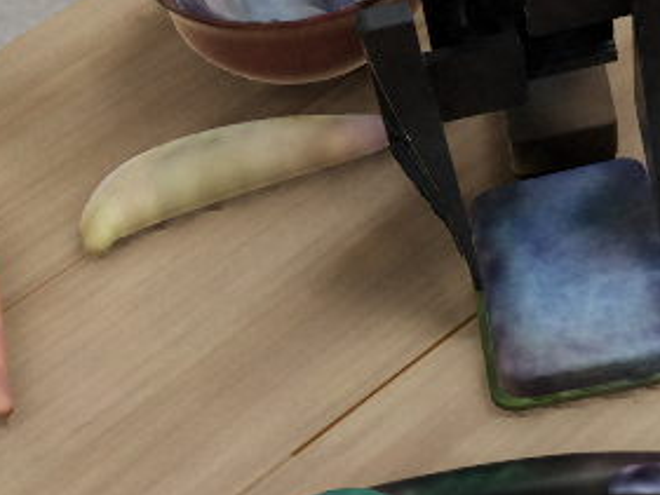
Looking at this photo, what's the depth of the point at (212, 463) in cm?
About 73.9 cm.
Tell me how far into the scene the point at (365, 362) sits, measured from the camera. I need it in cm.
About 76.7 cm.
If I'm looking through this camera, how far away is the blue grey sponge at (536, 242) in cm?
About 77.7 cm.
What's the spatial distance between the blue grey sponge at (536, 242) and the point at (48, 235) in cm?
About 22.4 cm.
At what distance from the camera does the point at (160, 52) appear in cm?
About 94.0 cm.
